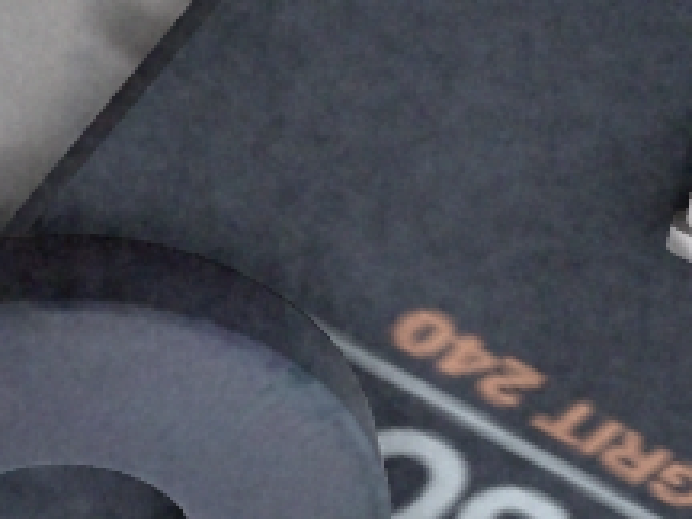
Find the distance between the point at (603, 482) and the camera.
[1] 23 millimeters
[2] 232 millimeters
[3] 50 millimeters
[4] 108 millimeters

2

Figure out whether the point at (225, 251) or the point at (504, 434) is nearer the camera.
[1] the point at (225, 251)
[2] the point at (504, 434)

1

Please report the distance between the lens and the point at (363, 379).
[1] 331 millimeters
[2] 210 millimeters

2

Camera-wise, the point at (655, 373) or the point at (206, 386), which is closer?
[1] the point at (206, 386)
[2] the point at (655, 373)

1

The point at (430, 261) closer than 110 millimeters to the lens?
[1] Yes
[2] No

2

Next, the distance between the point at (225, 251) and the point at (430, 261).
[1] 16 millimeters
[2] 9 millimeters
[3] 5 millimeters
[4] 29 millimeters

4

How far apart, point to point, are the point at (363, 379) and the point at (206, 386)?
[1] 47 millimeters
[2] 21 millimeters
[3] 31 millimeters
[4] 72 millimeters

3

